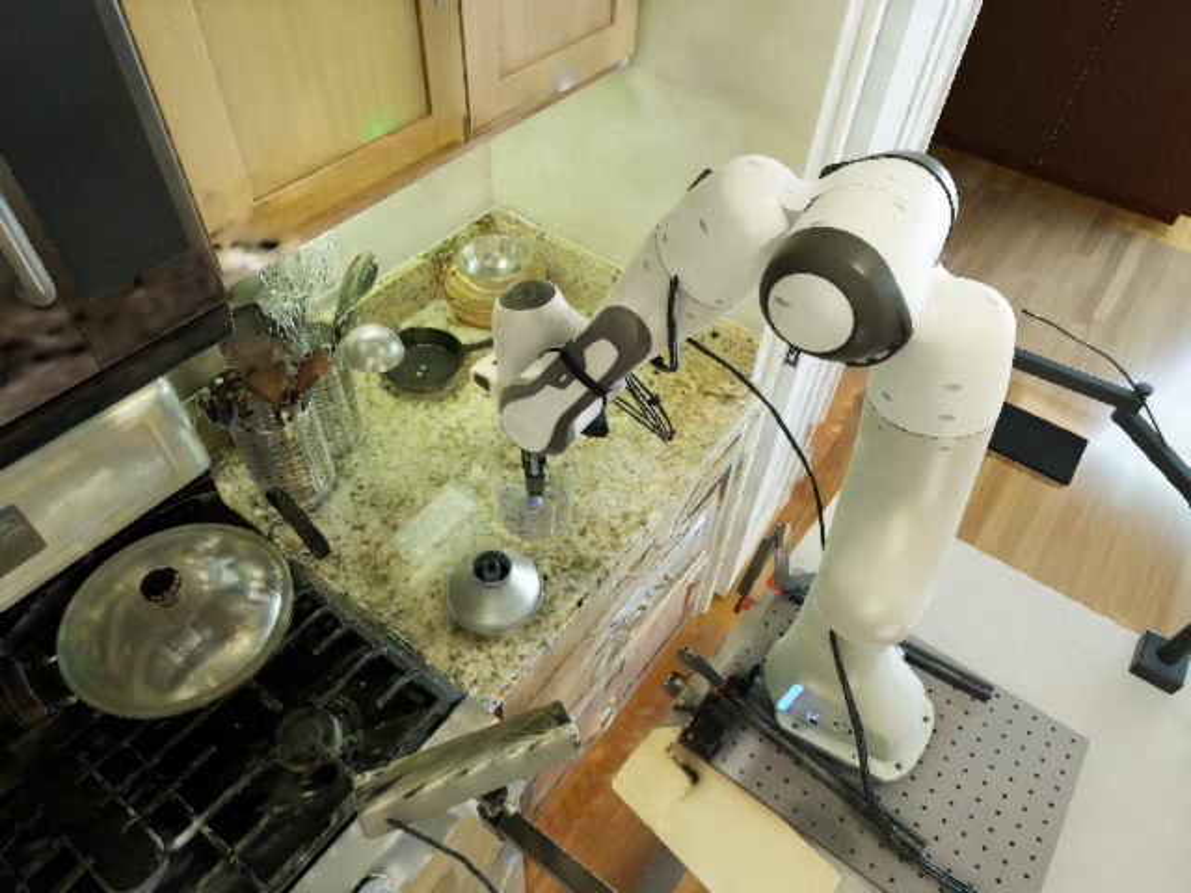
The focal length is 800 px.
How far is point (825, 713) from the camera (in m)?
1.002
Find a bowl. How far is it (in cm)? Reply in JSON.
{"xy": [494, 253], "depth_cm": 152.2}
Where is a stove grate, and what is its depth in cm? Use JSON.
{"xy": [12, 879], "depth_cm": 85.3}
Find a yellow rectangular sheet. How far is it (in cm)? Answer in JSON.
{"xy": [693, 815], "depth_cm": 98.6}
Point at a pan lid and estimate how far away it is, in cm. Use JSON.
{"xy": [198, 590], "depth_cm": 98.2}
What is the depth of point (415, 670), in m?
1.040
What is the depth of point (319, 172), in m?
0.832
